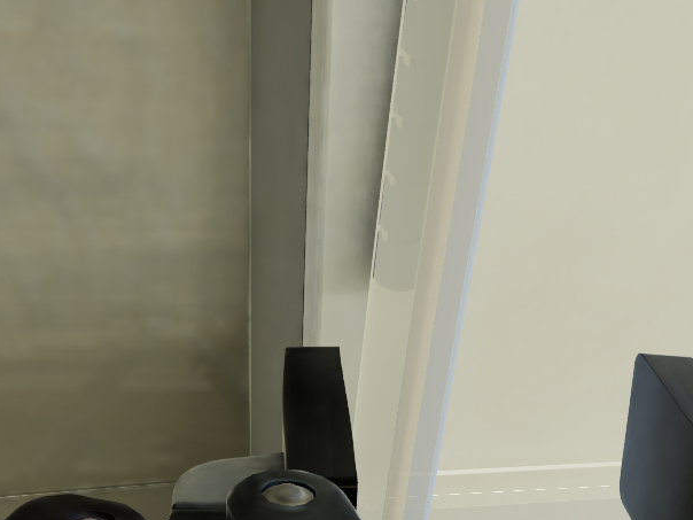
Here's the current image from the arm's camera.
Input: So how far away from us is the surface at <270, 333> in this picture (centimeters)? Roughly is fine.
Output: About 46 cm from the camera.
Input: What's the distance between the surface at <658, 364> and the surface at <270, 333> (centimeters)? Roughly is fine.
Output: ~31 cm
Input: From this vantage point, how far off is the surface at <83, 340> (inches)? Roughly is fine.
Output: Looks like 21 in.
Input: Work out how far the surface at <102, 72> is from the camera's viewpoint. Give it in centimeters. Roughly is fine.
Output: Close to 47 cm.
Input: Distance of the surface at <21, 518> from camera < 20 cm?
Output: yes
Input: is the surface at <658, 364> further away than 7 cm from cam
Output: yes
